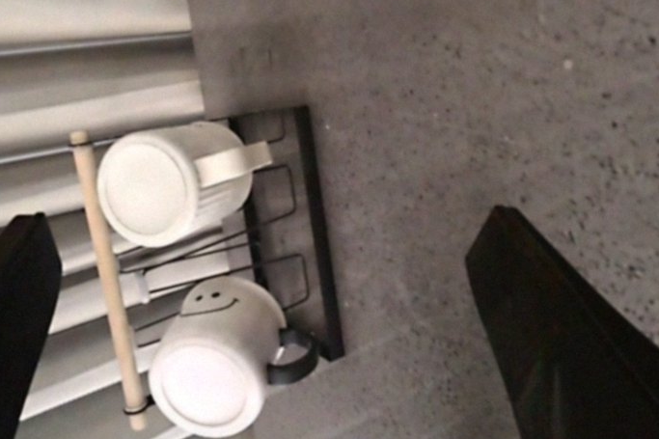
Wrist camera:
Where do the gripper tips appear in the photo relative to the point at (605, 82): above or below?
below
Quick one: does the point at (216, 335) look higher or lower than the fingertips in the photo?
lower
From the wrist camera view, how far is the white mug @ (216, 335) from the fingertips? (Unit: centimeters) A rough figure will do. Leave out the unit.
25
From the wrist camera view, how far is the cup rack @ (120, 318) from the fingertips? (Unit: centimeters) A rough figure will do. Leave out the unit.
32
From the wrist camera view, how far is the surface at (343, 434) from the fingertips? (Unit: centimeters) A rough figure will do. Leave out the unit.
43
